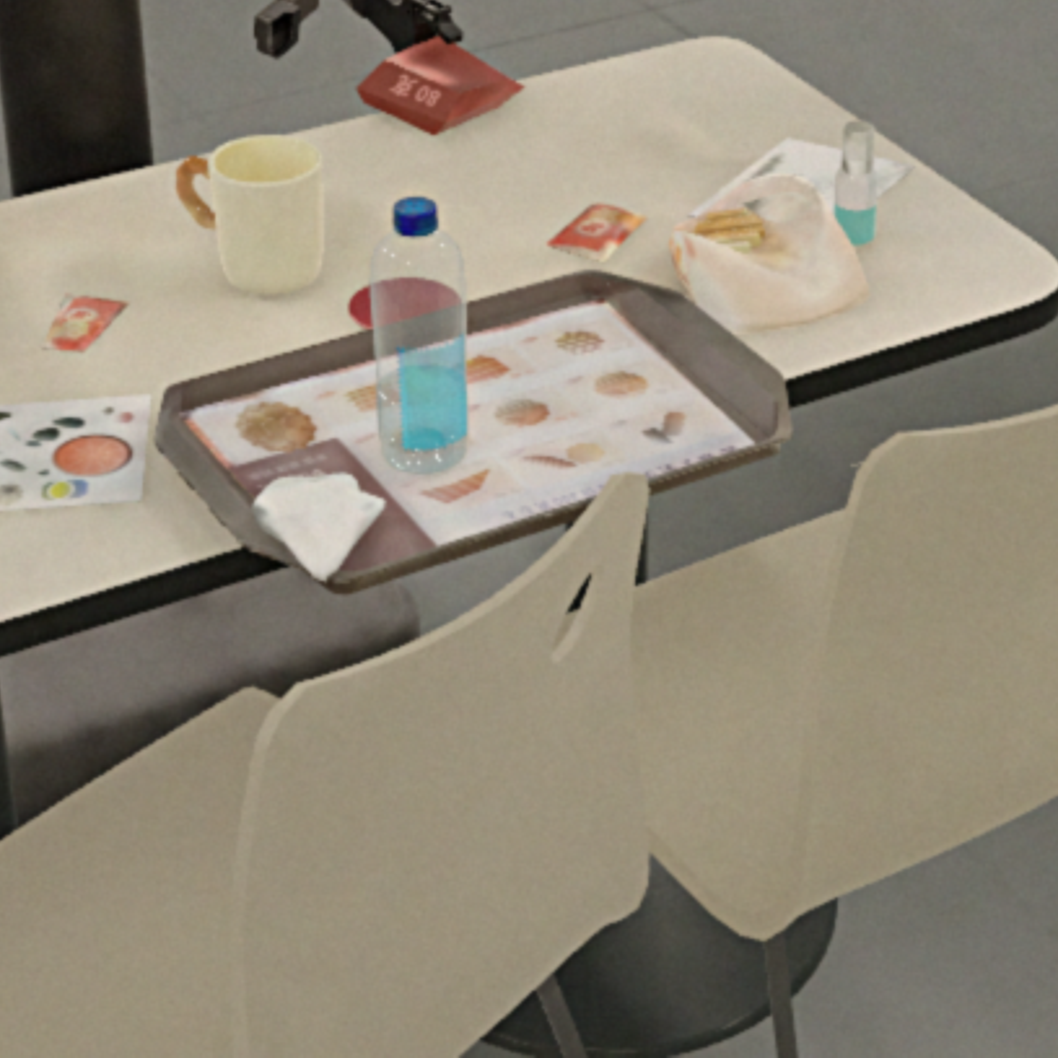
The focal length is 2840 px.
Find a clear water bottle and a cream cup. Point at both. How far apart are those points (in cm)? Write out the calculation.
Clear water bottle: pixel (416, 423), depth ≈ 201.7 cm
Cream cup: pixel (263, 247), depth ≈ 225.4 cm
Difference across the image ≈ 19.9 cm
Depth difference = 225.4 - 201.7 = 23.7 cm
Straight-line distance = √(difference across the image² + depth difference²) = √(19.9² + 23.7²) = 30.9 cm
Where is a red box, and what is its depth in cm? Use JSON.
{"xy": [429, 102], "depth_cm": 255.8}
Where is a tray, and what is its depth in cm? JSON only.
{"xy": [670, 322], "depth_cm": 222.8}
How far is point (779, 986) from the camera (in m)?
2.180
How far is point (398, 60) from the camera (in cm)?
259.9
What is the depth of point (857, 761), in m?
2.034
